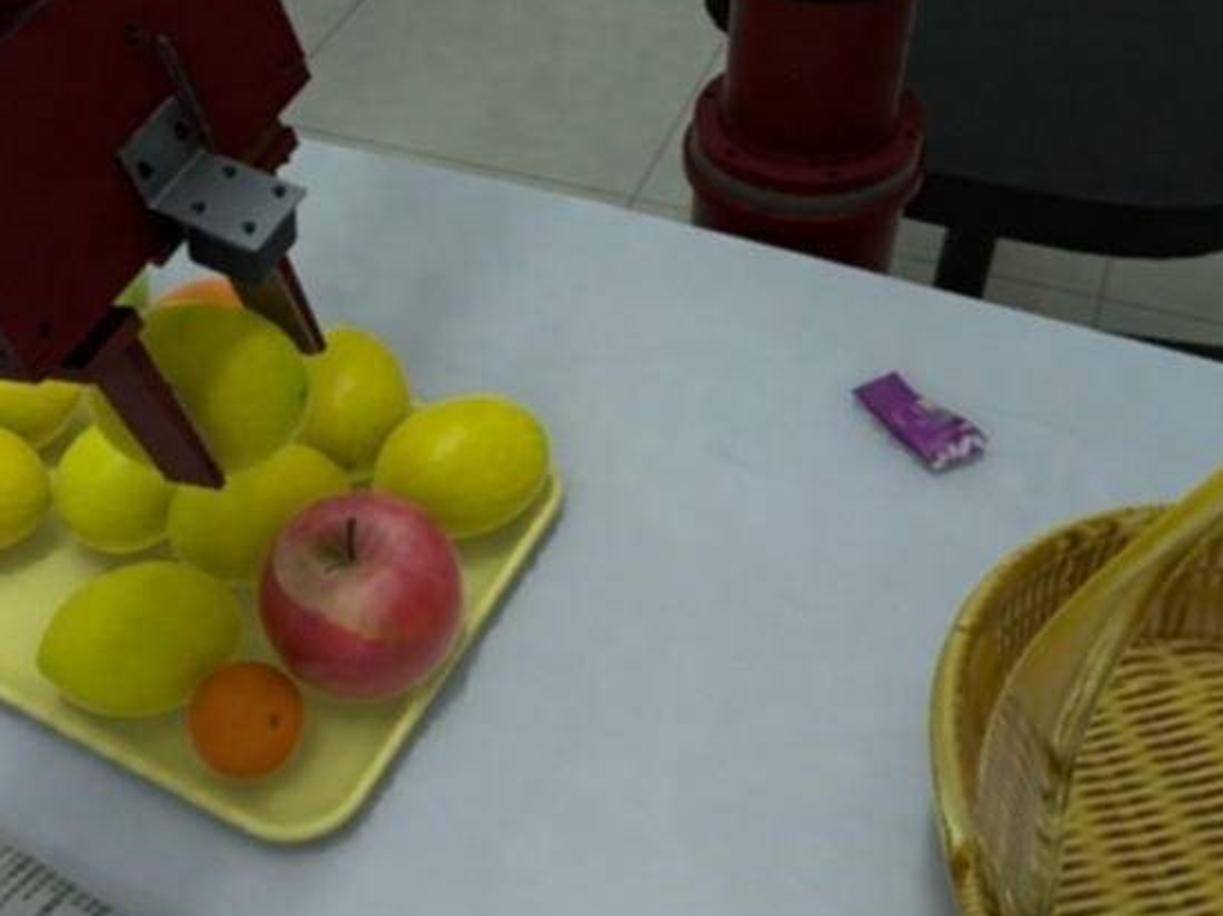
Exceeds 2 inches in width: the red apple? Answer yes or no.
yes

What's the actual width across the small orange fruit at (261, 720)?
Close to 1.8 inches.

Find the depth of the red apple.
It's about 21.0 inches away.

